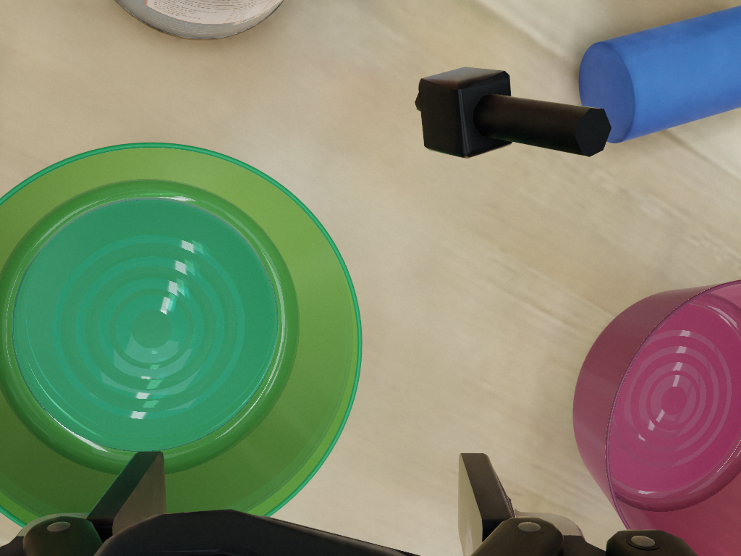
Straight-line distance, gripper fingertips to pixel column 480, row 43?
0.193 m
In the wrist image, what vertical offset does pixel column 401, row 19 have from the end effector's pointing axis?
0.128 m up
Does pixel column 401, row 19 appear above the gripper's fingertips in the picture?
yes
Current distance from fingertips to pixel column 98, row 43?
0.173 m
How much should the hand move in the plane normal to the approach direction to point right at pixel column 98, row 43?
0.079 m left, then 0.115 m up
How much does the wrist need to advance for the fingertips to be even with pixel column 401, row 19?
0.132 m
